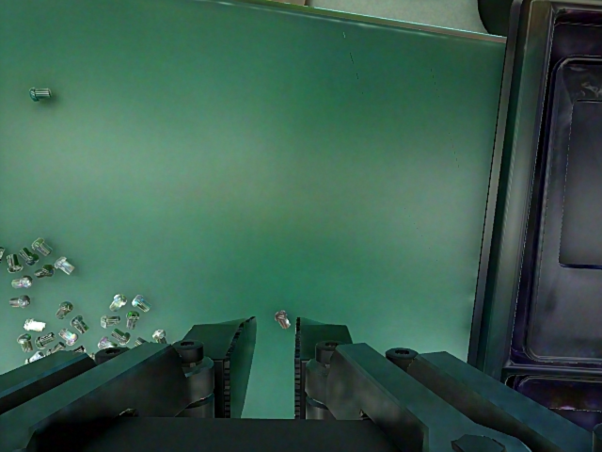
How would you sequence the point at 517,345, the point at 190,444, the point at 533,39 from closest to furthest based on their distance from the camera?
the point at 190,444, the point at 533,39, the point at 517,345

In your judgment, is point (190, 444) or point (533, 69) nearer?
point (190, 444)

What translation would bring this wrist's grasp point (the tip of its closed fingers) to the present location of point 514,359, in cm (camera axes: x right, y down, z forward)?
(8.9, 1.8, 2.5)

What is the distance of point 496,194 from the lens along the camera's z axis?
181 millimetres

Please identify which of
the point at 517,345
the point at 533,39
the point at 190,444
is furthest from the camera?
the point at 517,345

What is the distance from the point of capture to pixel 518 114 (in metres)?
0.173

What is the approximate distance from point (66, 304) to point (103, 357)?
11.0 cm

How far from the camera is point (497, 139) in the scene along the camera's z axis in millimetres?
179

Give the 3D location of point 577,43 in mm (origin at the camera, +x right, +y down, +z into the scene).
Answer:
(99, -65, 175)

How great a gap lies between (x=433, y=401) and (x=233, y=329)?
0.069 m

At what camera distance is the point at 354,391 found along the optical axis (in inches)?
2.92

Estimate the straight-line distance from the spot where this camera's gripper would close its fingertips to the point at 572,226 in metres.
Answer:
0.117

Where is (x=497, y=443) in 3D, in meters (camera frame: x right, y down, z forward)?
(0.020, 0.023, 0.051)

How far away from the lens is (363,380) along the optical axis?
71 mm

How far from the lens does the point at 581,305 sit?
0.182 m

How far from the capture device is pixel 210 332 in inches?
4.65

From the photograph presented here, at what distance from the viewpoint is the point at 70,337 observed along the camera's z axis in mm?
183

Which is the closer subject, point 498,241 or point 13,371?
point 13,371

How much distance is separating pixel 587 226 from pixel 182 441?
0.175 metres

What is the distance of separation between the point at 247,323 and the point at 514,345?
11.4 cm

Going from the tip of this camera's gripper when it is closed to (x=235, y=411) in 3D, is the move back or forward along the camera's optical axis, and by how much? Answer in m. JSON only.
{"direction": "back", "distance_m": 0.053}

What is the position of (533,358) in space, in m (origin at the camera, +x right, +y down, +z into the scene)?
(0.088, 0.050, 0.184)

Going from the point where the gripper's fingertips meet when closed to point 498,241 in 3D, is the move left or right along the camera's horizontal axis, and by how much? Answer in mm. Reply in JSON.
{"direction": "right", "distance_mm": 80}

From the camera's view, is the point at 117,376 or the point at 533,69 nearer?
the point at 117,376

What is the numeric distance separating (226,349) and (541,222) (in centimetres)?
12.9

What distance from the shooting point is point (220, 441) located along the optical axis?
63 millimetres
